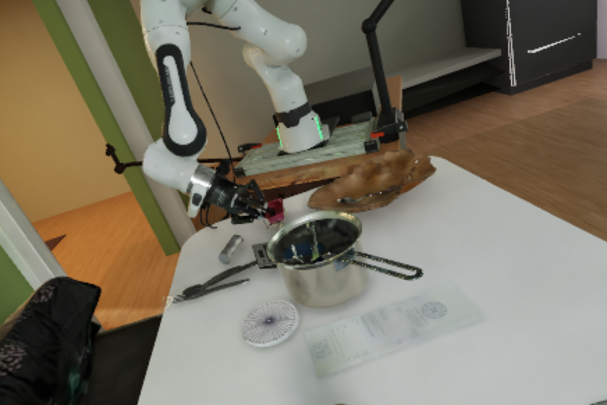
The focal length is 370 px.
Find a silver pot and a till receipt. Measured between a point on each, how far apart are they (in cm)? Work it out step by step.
Silver pot: at (322, 279), depth ≈ 59.9 cm
Till receipt: at (435, 312), depth ≈ 54.7 cm
Gap in the image plane ≈ 16.1 cm
Depth gap = 59.9 − 54.7 = 5.2 cm
Total distance = √(gap in the image plane² + depth gap²) = √(16.1² + 5.2²) = 16.9 cm
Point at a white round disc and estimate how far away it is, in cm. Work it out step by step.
Location: (283, 313)
Edges: (243, 336), (296, 310)
Span in the image = √((296 − 243)² + (336 − 310)²) = 59 px
True span ≈ 10.0 cm
Distance from the camera = focal length × true span ÷ span in the image = 370 × 10.0 ÷ 59 = 62.7 cm
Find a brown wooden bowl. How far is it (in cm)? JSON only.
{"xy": [386, 164], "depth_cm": 96.4}
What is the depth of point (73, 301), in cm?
105.0
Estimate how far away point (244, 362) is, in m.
0.591
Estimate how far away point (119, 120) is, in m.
2.432
